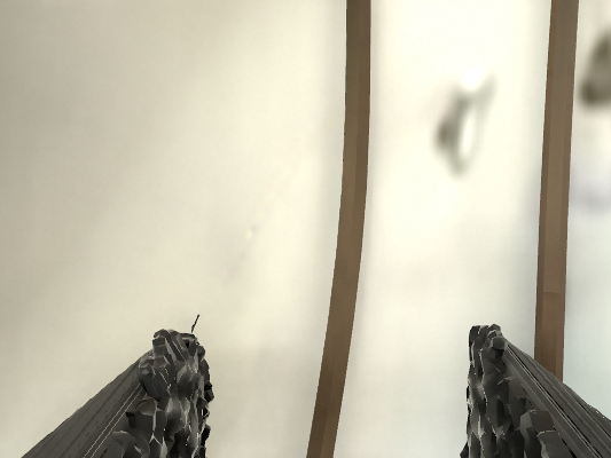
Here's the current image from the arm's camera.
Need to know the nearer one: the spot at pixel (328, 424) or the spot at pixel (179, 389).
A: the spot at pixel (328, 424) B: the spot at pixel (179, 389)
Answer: B
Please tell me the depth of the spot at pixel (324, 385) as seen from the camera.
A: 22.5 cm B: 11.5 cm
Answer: B
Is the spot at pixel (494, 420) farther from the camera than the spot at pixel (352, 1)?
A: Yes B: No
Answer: B
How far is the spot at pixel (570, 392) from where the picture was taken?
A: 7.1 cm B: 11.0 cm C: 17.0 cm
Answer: A
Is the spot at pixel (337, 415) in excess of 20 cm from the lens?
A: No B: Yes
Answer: A
